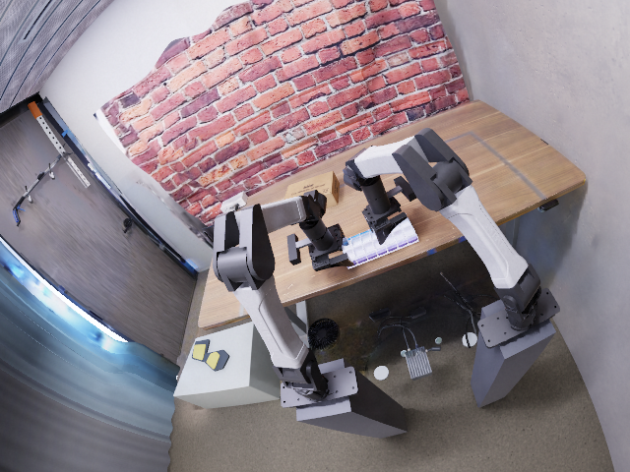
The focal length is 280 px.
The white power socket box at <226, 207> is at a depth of 1.4 metres.
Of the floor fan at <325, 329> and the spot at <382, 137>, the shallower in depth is the spot at <382, 137>.
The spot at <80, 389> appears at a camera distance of 1.1 metres.
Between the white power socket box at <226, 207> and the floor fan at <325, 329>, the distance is 0.9 metres.
